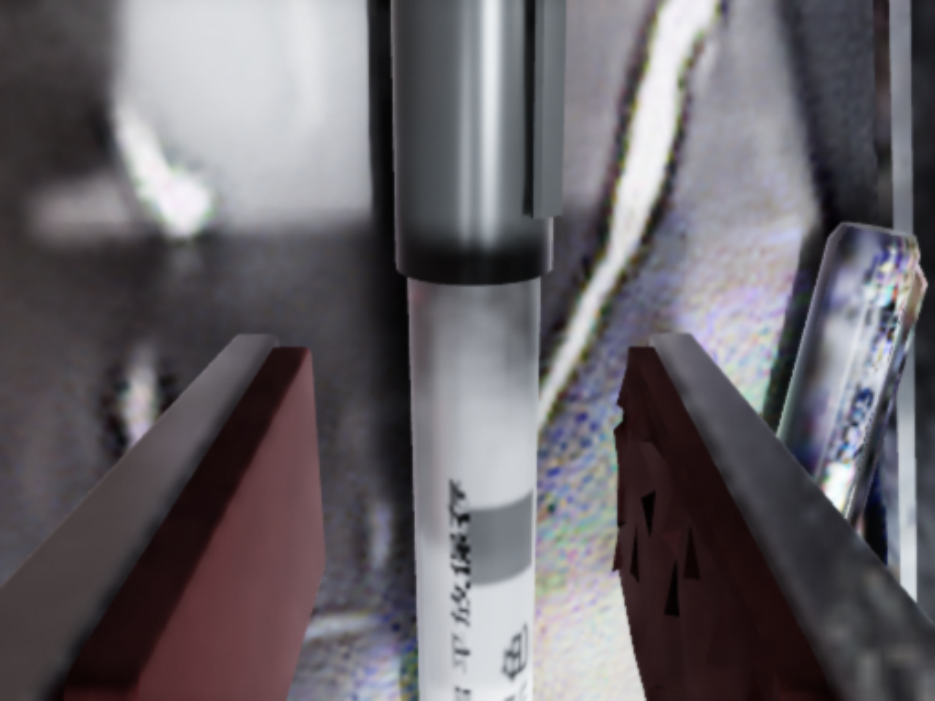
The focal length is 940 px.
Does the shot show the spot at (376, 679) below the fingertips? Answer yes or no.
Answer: Yes
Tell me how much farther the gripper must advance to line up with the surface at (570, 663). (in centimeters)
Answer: Around 2.5 centimeters
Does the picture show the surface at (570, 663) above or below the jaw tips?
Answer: Below
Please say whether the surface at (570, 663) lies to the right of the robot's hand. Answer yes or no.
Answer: Yes
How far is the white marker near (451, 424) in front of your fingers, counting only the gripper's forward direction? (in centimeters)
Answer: Around 0.8 centimeters
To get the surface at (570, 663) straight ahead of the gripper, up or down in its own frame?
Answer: Down
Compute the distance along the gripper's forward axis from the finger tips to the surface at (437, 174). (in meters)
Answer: Around 0.007 meters
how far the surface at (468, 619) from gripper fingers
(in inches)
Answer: Around 0.9 inches
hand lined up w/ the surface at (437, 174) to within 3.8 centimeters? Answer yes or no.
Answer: Yes
